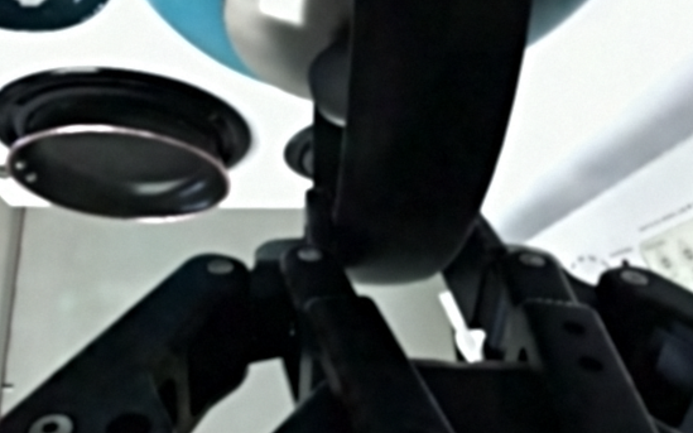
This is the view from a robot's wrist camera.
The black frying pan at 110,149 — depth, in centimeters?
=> 55.7 cm
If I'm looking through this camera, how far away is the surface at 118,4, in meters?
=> 0.384 m
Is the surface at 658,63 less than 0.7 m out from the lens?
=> Yes
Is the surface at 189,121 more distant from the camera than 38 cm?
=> Yes
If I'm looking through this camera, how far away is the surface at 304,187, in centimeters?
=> 71.2 cm
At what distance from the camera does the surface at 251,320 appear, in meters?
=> 0.117 m
